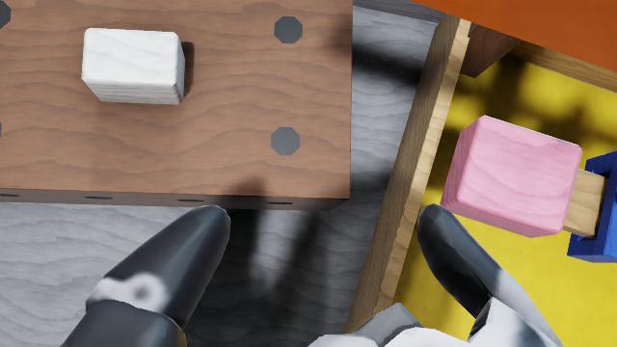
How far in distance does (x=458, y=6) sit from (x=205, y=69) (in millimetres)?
140

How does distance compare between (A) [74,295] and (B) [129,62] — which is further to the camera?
(A) [74,295]

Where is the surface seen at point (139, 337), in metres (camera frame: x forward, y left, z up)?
(0.113, 0.028, -0.027)

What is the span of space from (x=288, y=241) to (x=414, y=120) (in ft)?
0.22

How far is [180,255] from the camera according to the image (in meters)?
0.12

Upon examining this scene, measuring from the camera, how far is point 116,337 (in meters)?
0.11

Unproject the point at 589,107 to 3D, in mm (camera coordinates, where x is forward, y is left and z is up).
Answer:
(281, -115, 27)

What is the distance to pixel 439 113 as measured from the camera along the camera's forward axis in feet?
0.78

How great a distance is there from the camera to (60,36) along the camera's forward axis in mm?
212

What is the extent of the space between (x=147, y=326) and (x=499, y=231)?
0.19 metres

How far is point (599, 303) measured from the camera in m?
0.27

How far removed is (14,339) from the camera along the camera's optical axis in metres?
0.26

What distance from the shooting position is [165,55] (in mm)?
191

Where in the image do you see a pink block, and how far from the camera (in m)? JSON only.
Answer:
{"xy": [486, 184], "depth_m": 0.171}

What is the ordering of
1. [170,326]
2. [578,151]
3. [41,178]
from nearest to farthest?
[170,326], [578,151], [41,178]

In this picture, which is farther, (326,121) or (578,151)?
(326,121)

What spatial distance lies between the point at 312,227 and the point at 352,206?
0.059 ft

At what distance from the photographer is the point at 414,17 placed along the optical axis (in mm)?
288
